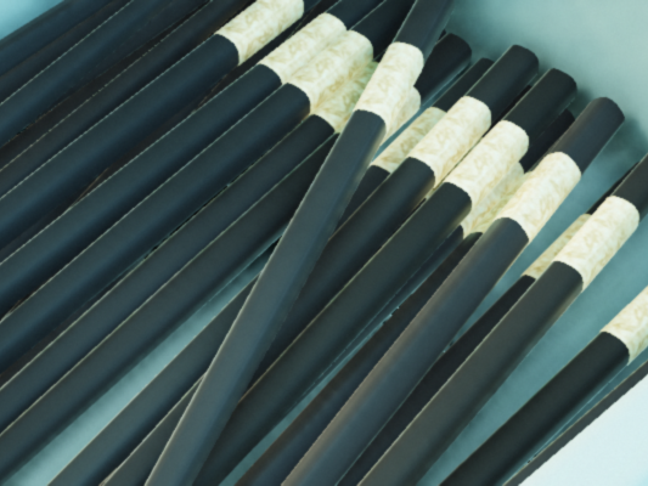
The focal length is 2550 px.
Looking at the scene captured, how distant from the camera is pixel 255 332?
45.5 centimetres

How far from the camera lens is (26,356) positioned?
1.530 ft

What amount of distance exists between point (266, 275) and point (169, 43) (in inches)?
2.94

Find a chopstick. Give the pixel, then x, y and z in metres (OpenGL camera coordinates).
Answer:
[424,428], at (0.018, -0.033, -0.448)

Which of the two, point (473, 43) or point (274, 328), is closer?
point (274, 328)

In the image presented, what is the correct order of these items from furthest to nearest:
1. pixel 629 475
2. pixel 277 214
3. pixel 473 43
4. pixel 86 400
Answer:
1. pixel 473 43
2. pixel 277 214
3. pixel 86 400
4. pixel 629 475

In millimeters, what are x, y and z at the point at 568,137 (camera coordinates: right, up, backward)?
(48, 21, -496)

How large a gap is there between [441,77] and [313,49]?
2.7 cm

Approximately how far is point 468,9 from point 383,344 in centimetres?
9.0

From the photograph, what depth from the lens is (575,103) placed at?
0.514m

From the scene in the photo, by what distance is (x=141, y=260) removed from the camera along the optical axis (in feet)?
1.603

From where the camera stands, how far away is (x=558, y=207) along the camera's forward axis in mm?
503

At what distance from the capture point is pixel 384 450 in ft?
1.486

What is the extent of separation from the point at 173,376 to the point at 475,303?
57 mm

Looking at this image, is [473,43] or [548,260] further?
[473,43]

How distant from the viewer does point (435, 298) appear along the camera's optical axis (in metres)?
0.469

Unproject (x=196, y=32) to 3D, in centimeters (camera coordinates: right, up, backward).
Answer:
(-2.6, 4.3, -52.2)

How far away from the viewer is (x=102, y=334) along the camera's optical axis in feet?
1.528
